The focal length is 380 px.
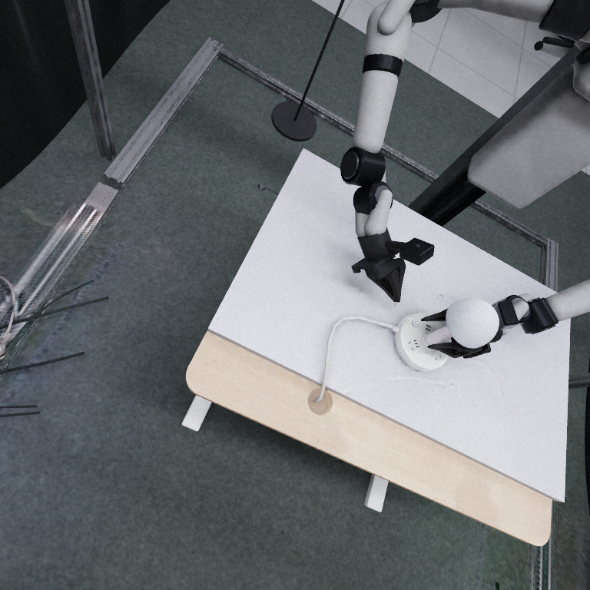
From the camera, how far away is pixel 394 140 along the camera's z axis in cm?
195.4

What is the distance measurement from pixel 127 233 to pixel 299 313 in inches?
35.06

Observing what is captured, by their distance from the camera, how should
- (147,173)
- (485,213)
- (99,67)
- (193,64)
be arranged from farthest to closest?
(485,213) → (193,64) → (147,173) → (99,67)

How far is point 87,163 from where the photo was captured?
1388 millimetres

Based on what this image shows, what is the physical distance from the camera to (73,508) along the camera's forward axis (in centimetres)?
102.9

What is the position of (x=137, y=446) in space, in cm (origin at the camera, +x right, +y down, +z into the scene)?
(-46.9, 45.3, 112.6)

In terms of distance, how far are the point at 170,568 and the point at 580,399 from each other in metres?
1.814

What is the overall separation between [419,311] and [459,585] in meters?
1.083

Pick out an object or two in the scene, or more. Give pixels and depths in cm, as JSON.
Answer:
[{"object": "white lamp power cord", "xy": [326, 369], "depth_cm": 69.3}, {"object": "white desk lamp", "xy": [476, 328], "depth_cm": 61.7}]

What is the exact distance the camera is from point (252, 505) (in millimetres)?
1166

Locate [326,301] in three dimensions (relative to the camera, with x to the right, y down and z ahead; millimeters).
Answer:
(63, 13, 767)

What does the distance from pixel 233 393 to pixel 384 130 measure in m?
0.527

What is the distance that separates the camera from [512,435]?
79.4cm

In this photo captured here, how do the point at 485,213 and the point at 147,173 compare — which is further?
the point at 485,213

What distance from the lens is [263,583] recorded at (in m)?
1.105

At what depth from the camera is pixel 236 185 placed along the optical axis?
1.557 m

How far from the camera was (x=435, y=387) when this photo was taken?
0.777 meters

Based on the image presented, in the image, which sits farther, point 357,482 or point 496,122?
point 357,482
